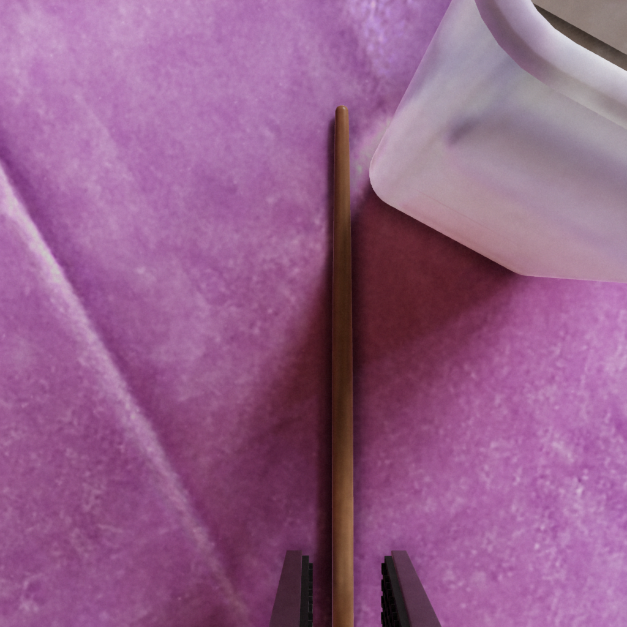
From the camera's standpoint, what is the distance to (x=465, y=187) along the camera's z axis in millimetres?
126

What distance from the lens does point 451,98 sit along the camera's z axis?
87 mm

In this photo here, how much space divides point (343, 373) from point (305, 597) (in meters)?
0.065

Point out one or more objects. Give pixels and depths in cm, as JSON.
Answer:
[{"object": "chopstick", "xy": [341, 280], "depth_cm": 21.1}]

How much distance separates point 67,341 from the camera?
21.8cm

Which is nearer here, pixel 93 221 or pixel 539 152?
pixel 539 152

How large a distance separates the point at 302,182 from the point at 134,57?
0.063 metres

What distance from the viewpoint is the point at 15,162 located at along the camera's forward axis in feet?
0.703

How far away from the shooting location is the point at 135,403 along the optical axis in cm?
21.8

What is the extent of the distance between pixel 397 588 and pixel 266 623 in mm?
61

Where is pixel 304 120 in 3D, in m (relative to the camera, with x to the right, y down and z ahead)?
(-0.003, -0.058, 0.214)

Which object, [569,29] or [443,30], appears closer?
[443,30]

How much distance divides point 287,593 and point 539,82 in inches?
5.77

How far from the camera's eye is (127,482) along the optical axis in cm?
22.0

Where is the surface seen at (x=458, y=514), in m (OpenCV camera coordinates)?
(0.045, 0.063, 0.221)

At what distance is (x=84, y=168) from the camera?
215mm

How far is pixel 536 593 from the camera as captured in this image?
8.76 inches

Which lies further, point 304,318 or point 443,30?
point 304,318
